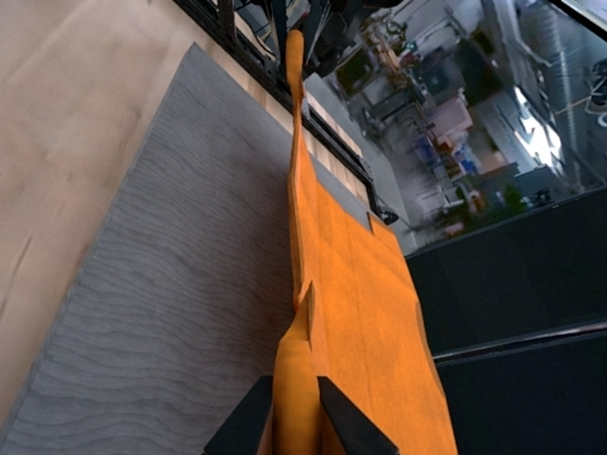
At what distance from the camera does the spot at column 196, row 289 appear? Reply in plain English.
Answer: The depth of the spot at column 196, row 289 is 18.2 cm.
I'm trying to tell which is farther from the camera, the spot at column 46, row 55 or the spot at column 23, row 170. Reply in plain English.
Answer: Of the spot at column 46, row 55 and the spot at column 23, row 170, the one with the larger depth is the spot at column 46, row 55.
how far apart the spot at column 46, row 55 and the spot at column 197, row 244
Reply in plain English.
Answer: Going straight from the spot at column 46, row 55 to the spot at column 197, row 244 covers 23.0 cm.
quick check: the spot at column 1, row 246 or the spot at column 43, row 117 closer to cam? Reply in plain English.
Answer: Depth-wise, of the spot at column 1, row 246 and the spot at column 43, row 117, the nearer is the spot at column 1, row 246.
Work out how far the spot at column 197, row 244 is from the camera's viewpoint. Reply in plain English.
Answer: The distance from the camera to the spot at column 197, row 244 is 19.7 cm.
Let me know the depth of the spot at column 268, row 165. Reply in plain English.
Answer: The distance from the camera to the spot at column 268, row 165 is 31.4 cm.
